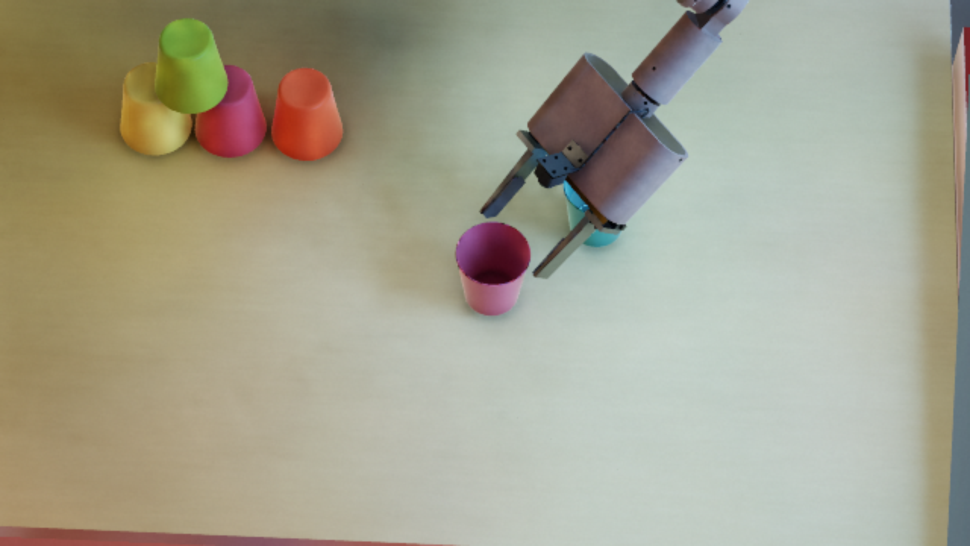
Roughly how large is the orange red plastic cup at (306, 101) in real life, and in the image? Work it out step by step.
Real span ≈ 10.0 cm
Edge pixels: (306, 68), (306, 160)
Span in pixels = 160 - 68 = 92 px
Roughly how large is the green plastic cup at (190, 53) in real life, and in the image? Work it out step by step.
Real span ≈ 10.1 cm
Edge pixels: (190, 18), (190, 113)
Span in pixels = 113 - 18 = 95 px
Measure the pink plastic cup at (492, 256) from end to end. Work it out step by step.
Real span ≈ 9.7 cm
Edge pixels: (492, 221), (492, 315)
Span in pixels = 315 - 221 = 94 px
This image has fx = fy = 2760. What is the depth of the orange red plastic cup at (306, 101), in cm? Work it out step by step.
Depth = focal length × real span / span in pixels = 2760 × 10.0 / 92 = 300.0 cm
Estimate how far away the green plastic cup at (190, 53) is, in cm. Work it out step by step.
Depth = focal length × real span / span in pixels = 2760 × 10.1 / 95 = 293.4 cm
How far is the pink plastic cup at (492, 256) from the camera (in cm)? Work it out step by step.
Depth = focal length × real span / span in pixels = 2760 × 9.7 / 94 = 284.8 cm
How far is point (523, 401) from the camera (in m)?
2.782
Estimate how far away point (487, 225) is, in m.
2.798
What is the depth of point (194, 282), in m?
2.846
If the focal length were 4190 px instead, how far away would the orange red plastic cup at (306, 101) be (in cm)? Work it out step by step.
Depth = focal length × real span / span in pixels = 4190 × 10.0 / 92 = 455.4 cm
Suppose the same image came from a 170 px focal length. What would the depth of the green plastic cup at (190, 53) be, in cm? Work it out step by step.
Depth = focal length × real span / span in pixels = 170 × 10.1 / 95 = 18.1 cm
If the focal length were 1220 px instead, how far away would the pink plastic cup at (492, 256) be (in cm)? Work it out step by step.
Depth = focal length × real span / span in pixels = 1220 × 9.7 / 94 = 125.9 cm
